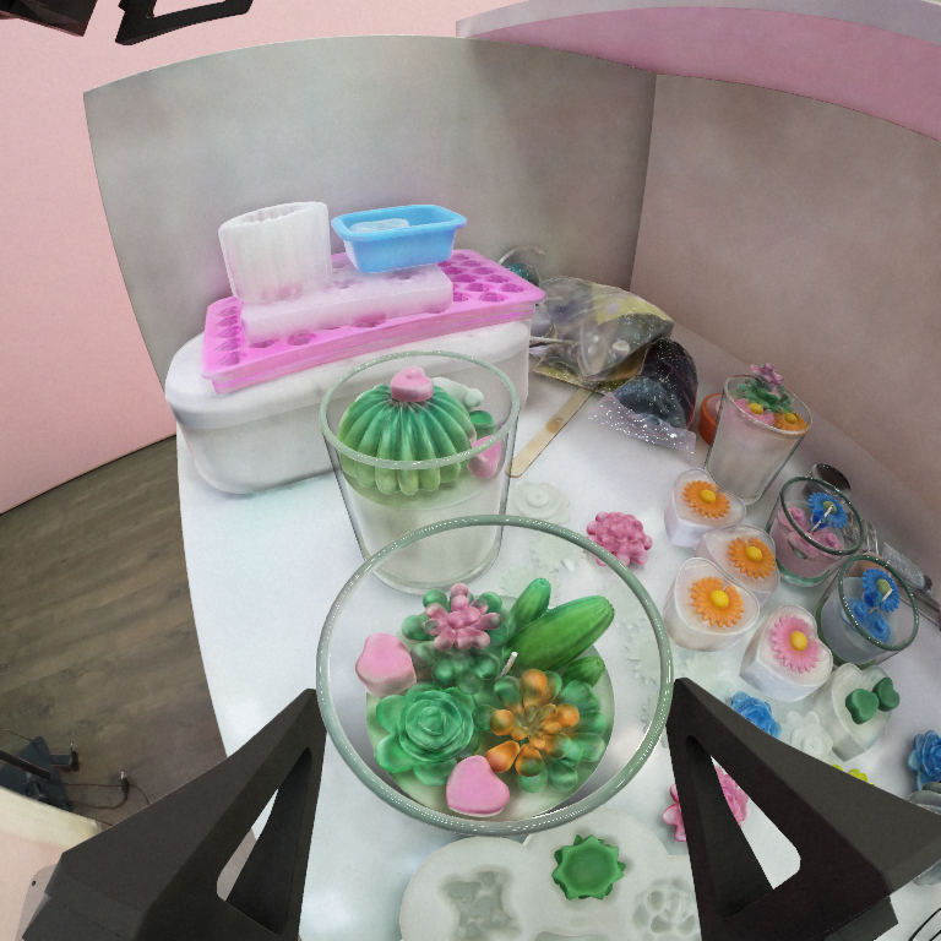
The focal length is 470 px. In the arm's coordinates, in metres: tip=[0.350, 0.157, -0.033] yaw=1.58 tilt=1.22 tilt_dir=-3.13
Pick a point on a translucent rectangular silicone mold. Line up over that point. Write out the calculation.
Translucent rectangular silicone mold: pixel (353, 302)
Where the gripper would land: (495, 719)
Error right in the image ≈ -0.068 m
Error up in the image ≈ 0.192 m
Image right, in the arm's axes = (cos(yaw), sin(yaw)) = (cos(1.58), sin(1.58)) = (-0.009, 1.000)
Image up, in the arm's axes = (-sin(yaw), cos(yaw)) = (-1.000, -0.009)
Move = error right × image right + error up × image up = -0.068 × (-0.009, 1.000) + 0.192 × (-1.000, -0.009) = (-0.191, -0.070) m
Goal = tip + move = (0.350, 0.157) + (-0.191, -0.070) = (0.159, 0.087) m
Distance to move = √((-0.191)² + (-0.070)²) = 0.203 m
Lined up before the move (within 0.02 m)? 0.203 ≥ 0.02, so no
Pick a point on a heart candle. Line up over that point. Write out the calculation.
Heart candle: pixel (703, 625)
Where the gripper would land: (495, 719)
Error right in the image ≈ 0.096 m
Error up in the image ≈ 0.050 m
Image right, in the arm's axes = (cos(yaw), sin(yaw)) = (cos(1.58), sin(1.58)) = (-0.009, 1.000)
Image up, in the arm's axes = (-sin(yaw), cos(yaw)) = (-1.000, -0.009)
Move = error right × image right + error up × image up = 0.096 × (-0.009, 1.000) + 0.050 × (-1.000, -0.009) = (-0.051, 0.096) m
Goal = tip + move = (0.350, 0.157) + (-0.051, 0.096) = (0.299, 0.253) m
Distance to move = √((-0.051)² + 0.096²) = 0.109 m
Lined up before the move (within 0.02 m)? 0.109 ≥ 0.02, so no
